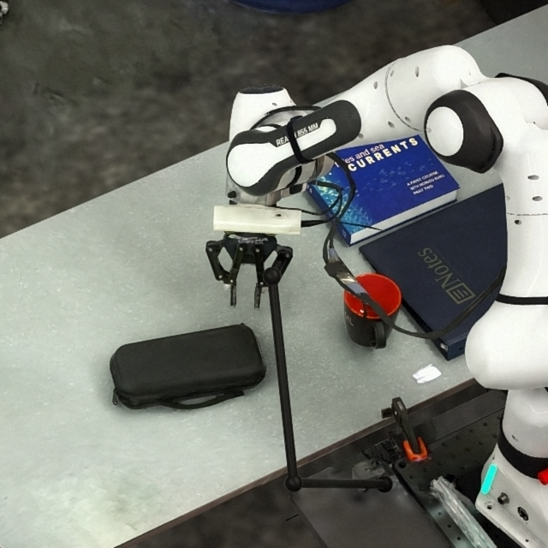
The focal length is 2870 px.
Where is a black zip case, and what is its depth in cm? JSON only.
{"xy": [152, 366], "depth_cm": 440.1}
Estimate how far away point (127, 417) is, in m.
4.411
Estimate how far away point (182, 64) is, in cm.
591.5
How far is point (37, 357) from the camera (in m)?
4.483
